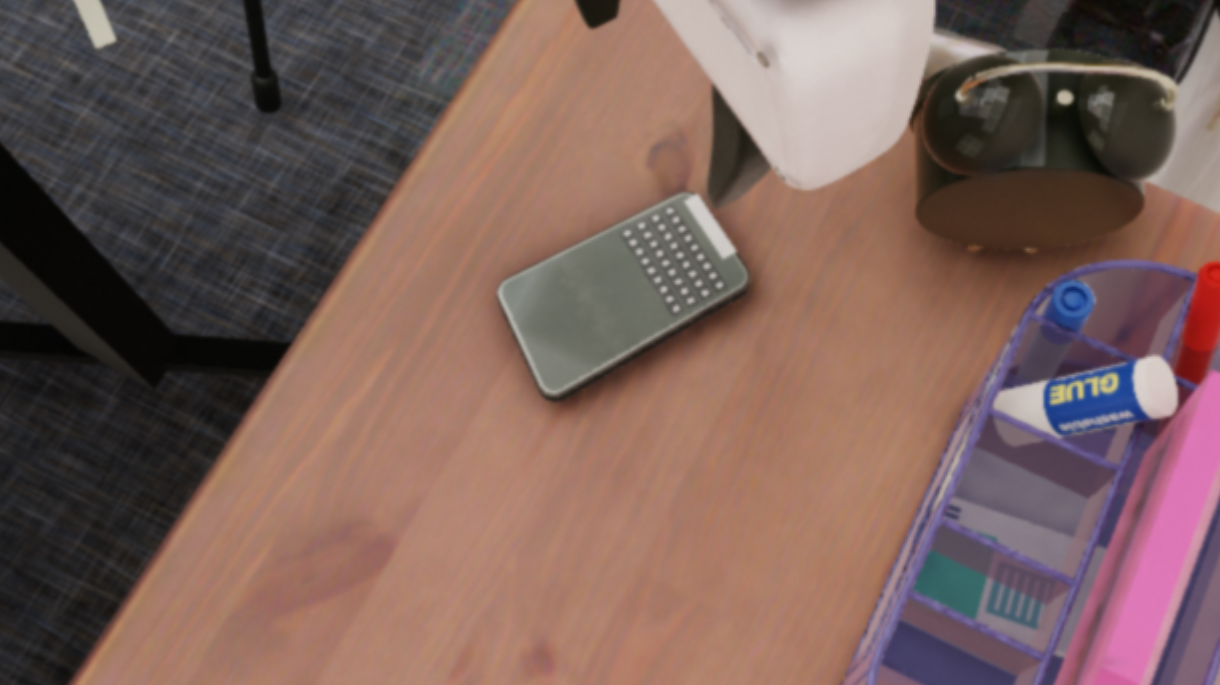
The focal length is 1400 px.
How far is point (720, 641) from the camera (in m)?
0.566
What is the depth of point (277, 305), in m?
1.420
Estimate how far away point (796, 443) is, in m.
0.596
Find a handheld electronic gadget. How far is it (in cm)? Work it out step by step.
Position in the image: (678, 287)
Opposite edges: (519, 346), (728, 241)
Span in the image = sqrt((728 - 519)^2 + (346 - 241)^2) = 234 px
True span: about 10.3 cm
Depth = focal length * true span / span in the image = 1400 * 10.3 / 234 = 61.6 cm
